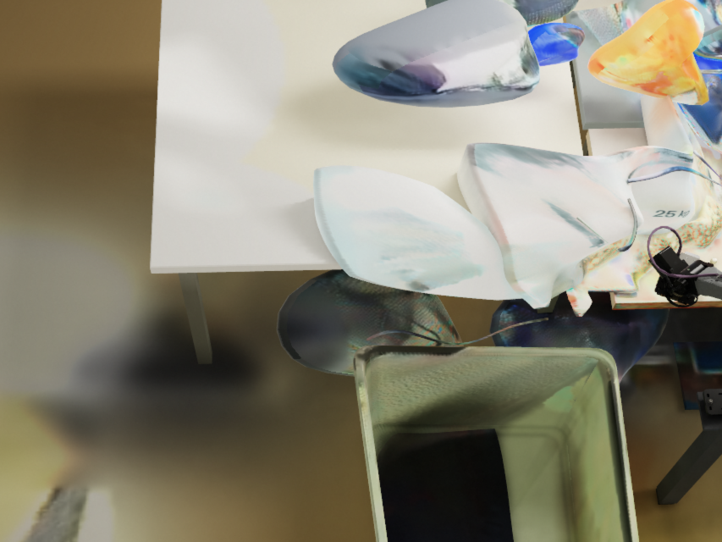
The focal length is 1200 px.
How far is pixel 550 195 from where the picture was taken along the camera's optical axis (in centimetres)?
314.2

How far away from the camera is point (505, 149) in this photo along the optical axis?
318.7 cm

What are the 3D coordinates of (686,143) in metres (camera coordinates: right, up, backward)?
(0.857, 0.336, -3.195)

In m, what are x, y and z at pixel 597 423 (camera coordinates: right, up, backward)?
(0.690, -0.446, -3.532)

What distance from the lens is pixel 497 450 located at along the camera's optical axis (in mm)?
3844

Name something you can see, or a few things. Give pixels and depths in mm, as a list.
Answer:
- off-white bin [545,479]: 3821 mm
- large white sack [588,205]: 3113 mm
- plastic bag [353,223]: 3273 mm

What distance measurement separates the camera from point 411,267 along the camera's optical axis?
10.714 ft

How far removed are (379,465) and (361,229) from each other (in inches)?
35.70

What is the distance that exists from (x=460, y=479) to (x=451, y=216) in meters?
0.981

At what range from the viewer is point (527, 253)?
3167mm

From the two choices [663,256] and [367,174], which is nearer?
[663,256]

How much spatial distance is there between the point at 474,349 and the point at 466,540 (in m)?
0.636

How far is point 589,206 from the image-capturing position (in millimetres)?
3112

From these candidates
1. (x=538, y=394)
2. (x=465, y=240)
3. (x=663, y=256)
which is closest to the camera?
(x=663, y=256)

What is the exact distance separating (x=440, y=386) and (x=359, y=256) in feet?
1.880

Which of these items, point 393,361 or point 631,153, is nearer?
point 631,153

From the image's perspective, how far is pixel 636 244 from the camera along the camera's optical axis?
10.920 feet

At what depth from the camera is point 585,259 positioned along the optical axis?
129.80 inches
